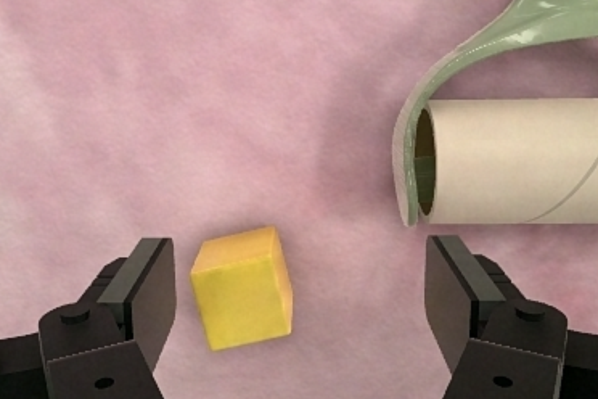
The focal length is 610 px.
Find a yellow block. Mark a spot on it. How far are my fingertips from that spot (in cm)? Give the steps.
Where the fingertips would meet: pixel (300, 275), depth ≈ 15.1 cm
Yellow block: pixel (241, 298), depth ≈ 22.3 cm
Forward = object depth − fingertip depth = 22.3 − 15.1 = 7.2 cm
Right of the fingertips ≈ -2.0 cm
Down from the fingertips ≈ 2.6 cm
Total distance = √(forward² + right² + down²) = √(7.2² + (-2.0)² + 2.6²) = 7.9 cm
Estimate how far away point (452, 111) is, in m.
0.208
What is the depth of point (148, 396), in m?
0.076
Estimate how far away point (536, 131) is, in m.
0.202
